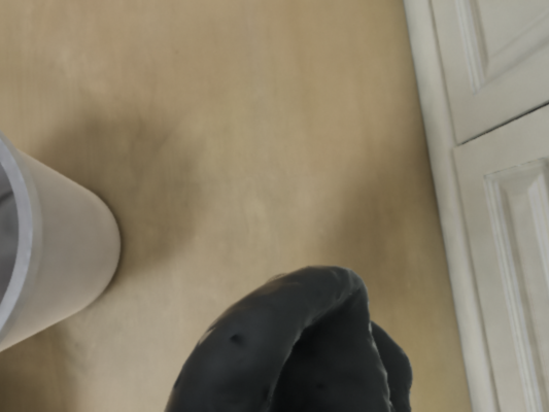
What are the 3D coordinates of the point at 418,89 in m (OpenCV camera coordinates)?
(0.237, -0.192, 0.544)

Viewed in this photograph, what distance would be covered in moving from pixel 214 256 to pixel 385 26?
1.533 feet

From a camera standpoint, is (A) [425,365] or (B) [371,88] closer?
(A) [425,365]

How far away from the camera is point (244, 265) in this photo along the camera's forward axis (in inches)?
18.89

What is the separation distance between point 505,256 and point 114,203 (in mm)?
500

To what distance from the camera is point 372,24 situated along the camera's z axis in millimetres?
554

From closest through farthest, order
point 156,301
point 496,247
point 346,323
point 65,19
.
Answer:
point 346,323 → point 496,247 → point 156,301 → point 65,19

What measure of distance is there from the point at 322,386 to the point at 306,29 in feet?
1.88

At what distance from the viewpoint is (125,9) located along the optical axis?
51.0cm

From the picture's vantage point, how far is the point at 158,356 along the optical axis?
0.45 metres

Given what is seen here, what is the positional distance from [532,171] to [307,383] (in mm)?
382

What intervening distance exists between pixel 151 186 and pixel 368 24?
1.426 ft

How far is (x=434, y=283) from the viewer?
0.51 m

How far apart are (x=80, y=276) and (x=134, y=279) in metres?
0.12

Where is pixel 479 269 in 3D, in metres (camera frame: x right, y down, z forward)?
(0.260, 0.080, 0.418)

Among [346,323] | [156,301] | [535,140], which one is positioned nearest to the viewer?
[346,323]

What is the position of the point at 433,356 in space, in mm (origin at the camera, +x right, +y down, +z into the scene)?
(236, 225, 492)

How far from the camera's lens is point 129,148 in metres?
0.48

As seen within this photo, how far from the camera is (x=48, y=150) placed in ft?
1.55

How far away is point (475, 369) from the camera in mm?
474

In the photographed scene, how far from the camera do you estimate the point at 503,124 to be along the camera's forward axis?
1.222 feet

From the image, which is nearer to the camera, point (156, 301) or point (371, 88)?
point (156, 301)

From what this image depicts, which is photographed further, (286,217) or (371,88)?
(371,88)
